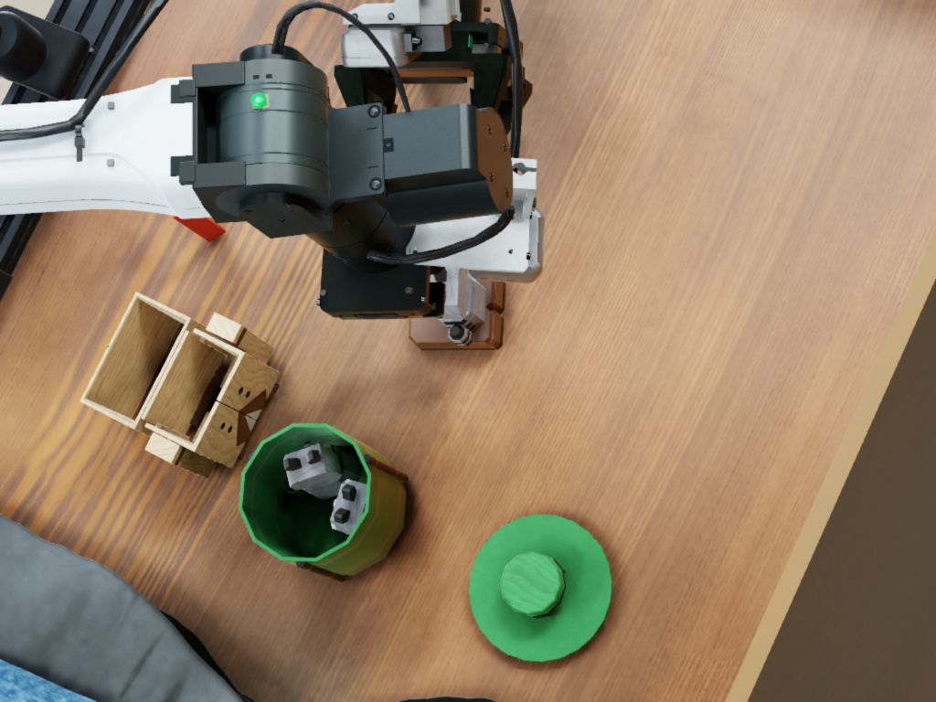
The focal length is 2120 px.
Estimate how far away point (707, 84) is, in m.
1.41
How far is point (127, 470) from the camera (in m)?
1.47
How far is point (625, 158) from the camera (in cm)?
141.2
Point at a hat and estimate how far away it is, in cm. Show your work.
Position in the image: (546, 589)
Edges: (517, 657), (564, 518)
Size in pixels = √((564 - 517)² + (657 - 518)²) = 147 px
True size ≈ 9.4 cm
Depth = focal length · true size / size in pixels = 2120 · 9.4 / 147 = 135.6 cm
